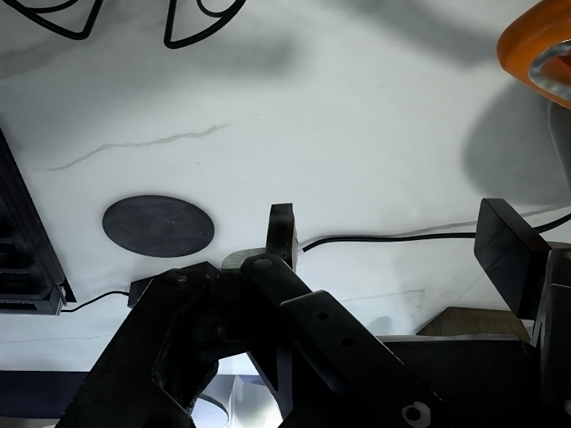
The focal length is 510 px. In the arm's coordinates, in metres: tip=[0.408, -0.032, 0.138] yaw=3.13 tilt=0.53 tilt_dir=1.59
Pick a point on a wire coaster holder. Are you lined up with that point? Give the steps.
Wire coaster holder: pixel (224, 18)
Spot straight below the gripper: above the picture
Offset right in the picture ~ -0.057 m
Offset up in the picture ~ 0.006 m, ignoring height (the point only appears below the landing spot because of the viewpoint)
Picture right, in the arm's axes = (cos(yaw), sin(yaw)) = (cos(3.13), sin(3.13)) = (-1.000, 0.012)
Picture up, in the arm's axes = (-sin(yaw), cos(yaw)) = (-0.012, -1.000)
Move = offset right * picture right + offset up * picture up = -0.057 * (-1.000, 0.012) + 0.006 * (-0.012, -1.000) = (0.057, -0.007) m
Target = tip + move = (0.408, -0.032) + (0.057, -0.007) = (0.465, -0.039) m
Distance to move = sqrt(0.057**2 + (-0.007)**2) = 0.057 m
Lined up (within 0.02 m)? 0.057 >= 0.02, so no
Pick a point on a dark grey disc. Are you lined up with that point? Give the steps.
Dark grey disc: pixel (157, 235)
Spot straight below the gripper: above the picture
Offset right in the picture ~ -0.168 m
Offset up in the picture ~ -0.294 m
Picture right, in the arm's axes = (cos(yaw), sin(yaw)) = (cos(3.13), sin(3.13)) = (-1.000, 0.012)
Picture up, in the arm's axes = (-sin(yaw), cos(yaw)) = (-0.012, -1.000)
Move = offset right * picture right + offset up * picture up = -0.168 * (-1.000, 0.012) + (-0.294) * (-0.012, -1.000) = (0.172, 0.292) m
Target = tip + move = (0.408, -0.032) + (0.172, 0.292) = (0.580, 0.260) m
Distance to move = sqrt(0.172**2 + 0.292**2) = 0.339 m
Lined up (within 0.02 m)? 0.339 >= 0.02, so no
